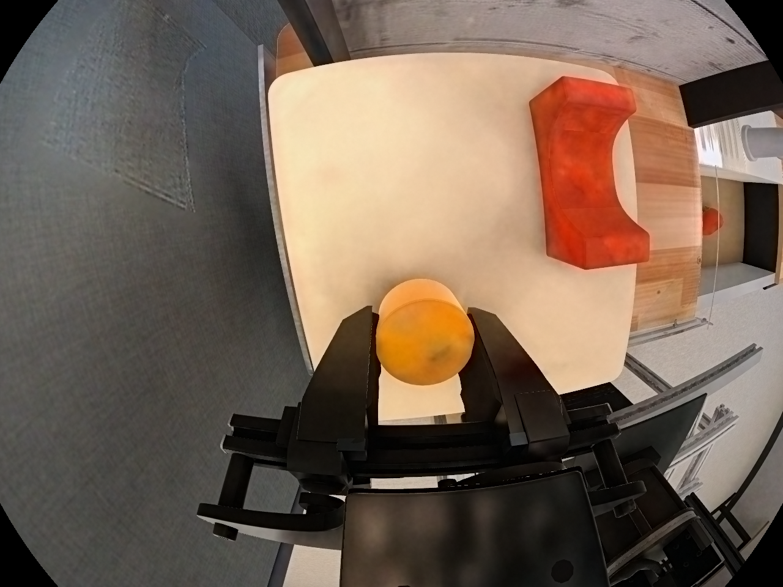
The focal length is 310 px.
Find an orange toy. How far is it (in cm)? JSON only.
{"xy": [437, 332], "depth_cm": 8.0}
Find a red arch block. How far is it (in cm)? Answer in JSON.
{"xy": [569, 191], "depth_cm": 9.1}
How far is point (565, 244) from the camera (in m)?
0.090
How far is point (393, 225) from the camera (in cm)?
10.7
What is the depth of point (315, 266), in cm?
11.2
